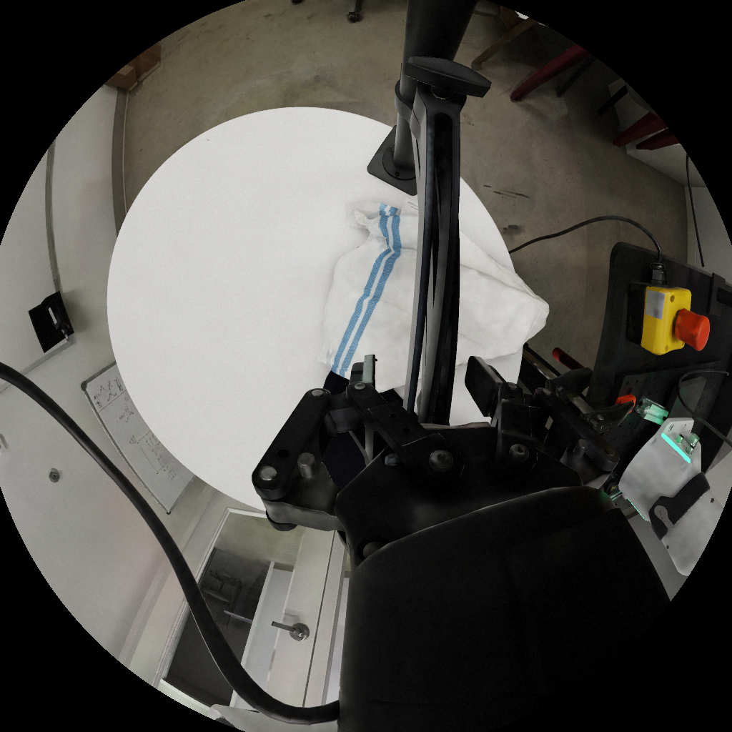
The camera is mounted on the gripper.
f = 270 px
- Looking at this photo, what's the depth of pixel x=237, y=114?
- 0.700 m.
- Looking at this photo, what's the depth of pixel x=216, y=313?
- 0.392 m.
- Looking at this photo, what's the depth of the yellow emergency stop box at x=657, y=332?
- 0.162 m.
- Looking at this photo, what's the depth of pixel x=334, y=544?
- 1.135 m.
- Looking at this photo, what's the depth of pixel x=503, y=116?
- 0.642 m.
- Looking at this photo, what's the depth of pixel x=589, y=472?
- 0.069 m.
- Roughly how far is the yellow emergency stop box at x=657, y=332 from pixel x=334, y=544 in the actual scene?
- 1.440 m.
